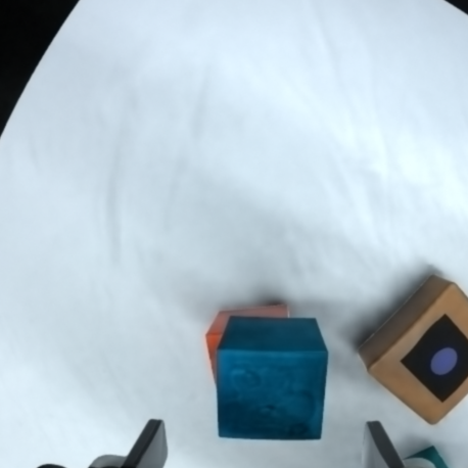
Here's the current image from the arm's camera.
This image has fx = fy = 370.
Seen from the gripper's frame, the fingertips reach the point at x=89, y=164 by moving 14 cm to the left, 13 cm up and 13 cm forward.
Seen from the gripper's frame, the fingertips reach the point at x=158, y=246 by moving 8 cm to the left, 7 cm up and 13 cm forward.
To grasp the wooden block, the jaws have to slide right.
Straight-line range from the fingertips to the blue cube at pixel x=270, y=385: 2 cm.
